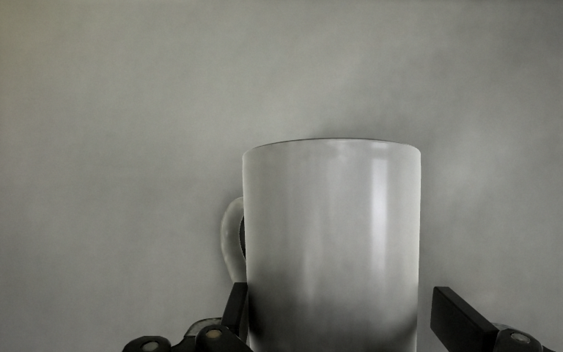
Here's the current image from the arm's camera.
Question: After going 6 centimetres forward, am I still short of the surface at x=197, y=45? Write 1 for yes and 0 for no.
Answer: 1

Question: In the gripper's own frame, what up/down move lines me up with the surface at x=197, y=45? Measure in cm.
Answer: 14.9 centimetres up

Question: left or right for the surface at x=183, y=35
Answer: left

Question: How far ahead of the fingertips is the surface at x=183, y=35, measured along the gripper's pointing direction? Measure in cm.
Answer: 11.0 centimetres

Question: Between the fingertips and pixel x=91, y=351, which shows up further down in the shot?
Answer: pixel x=91, y=351

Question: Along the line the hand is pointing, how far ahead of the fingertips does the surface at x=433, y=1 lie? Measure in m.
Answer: 0.058 metres

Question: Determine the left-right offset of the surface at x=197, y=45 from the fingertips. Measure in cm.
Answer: 9.3 centimetres to the left

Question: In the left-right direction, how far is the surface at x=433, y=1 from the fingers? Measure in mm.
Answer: 69 millimetres to the right

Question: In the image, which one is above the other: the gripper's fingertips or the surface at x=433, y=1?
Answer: the surface at x=433, y=1

